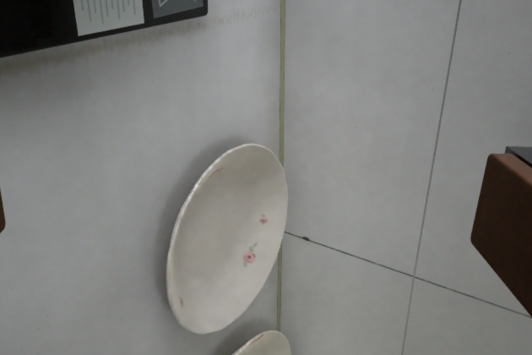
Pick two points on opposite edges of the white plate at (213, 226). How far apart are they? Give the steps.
Real span: about 18.5 cm
Edge pixels: (195, 332), (257, 144)
Span in the image = sqrt((257 - 195)^2 + (332 - 144)^2) = 198 px
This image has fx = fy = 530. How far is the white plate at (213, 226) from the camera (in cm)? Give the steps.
Distance = focal length * real span / span in the image = 530 * 18.5 / 198 = 49.5 cm
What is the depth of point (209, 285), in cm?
53.6
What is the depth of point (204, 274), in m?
0.530
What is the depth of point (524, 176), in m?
0.069
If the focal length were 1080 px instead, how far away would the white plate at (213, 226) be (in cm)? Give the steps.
Distance = focal length * real span / span in the image = 1080 * 18.5 / 198 = 100.9 cm
